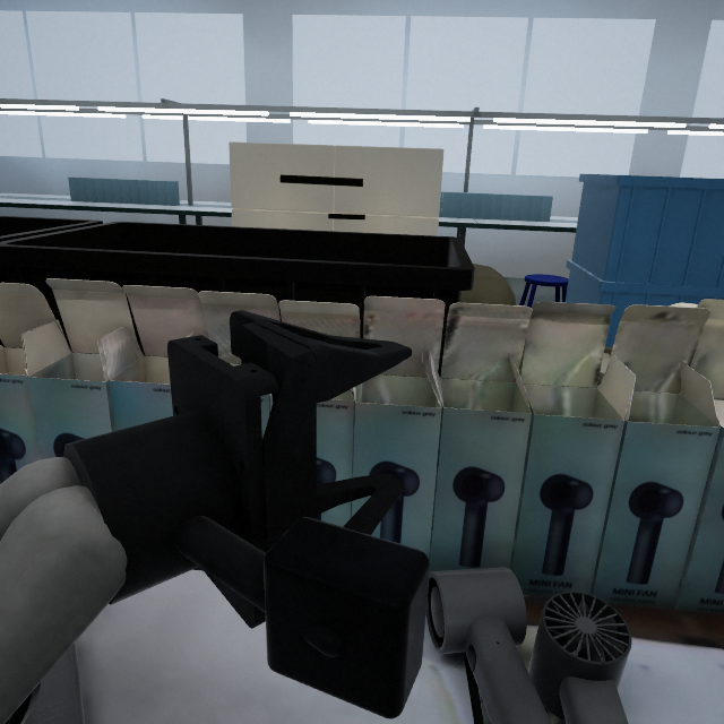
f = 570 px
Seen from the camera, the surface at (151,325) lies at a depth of 0.519 m.
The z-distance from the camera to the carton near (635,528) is 0.465 m.
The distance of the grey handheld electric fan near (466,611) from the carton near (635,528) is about 0.167 m.
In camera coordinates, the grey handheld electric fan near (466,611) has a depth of 0.401 m.
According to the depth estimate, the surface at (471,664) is 0.389 m from the camera.
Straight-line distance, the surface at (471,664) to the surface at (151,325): 0.380 m.
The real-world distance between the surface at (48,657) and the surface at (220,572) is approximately 0.051 m.
